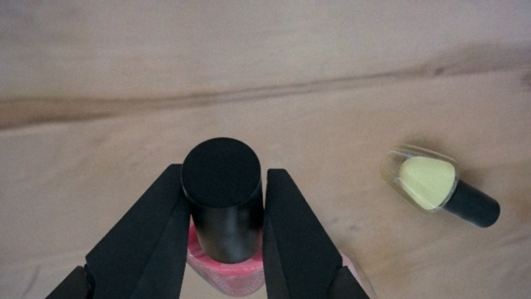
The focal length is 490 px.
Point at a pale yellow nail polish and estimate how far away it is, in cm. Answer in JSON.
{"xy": [433, 179], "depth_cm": 20.2}
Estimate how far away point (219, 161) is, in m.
0.093
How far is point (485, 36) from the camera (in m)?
0.214
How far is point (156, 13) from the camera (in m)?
0.162
